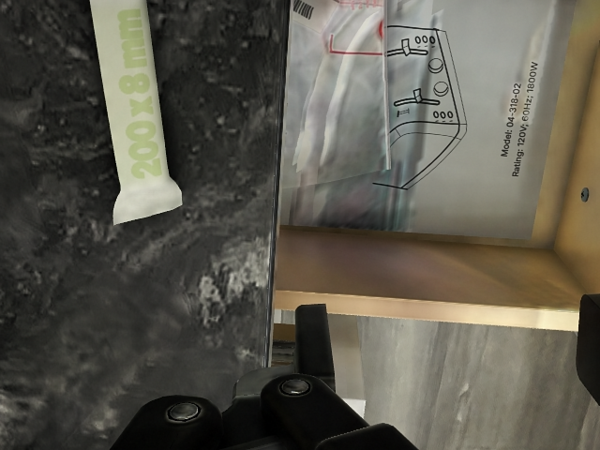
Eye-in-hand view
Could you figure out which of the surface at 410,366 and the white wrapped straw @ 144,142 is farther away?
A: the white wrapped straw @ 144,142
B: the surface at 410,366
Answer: B
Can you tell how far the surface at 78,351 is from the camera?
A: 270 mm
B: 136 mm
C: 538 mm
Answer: A
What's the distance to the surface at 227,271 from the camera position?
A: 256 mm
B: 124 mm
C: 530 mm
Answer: A
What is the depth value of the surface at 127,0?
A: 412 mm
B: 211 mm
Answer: B
